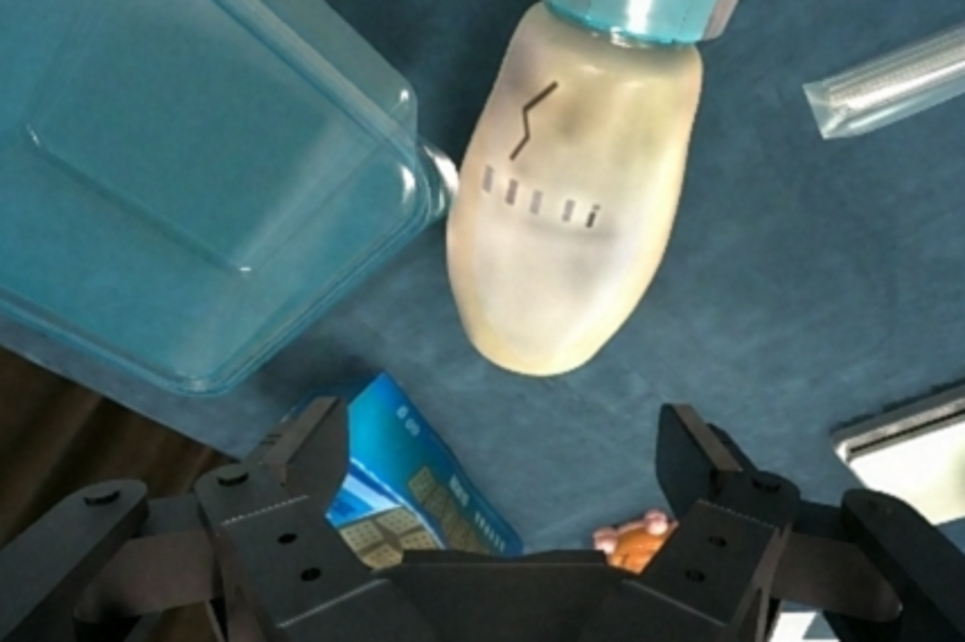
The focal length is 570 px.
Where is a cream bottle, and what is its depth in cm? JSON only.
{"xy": [517, 237], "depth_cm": 16.5}
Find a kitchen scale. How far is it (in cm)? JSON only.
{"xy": [950, 438], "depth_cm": 27.3}
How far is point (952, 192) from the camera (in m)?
0.20
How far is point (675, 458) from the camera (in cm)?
13.5
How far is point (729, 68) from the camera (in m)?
0.17
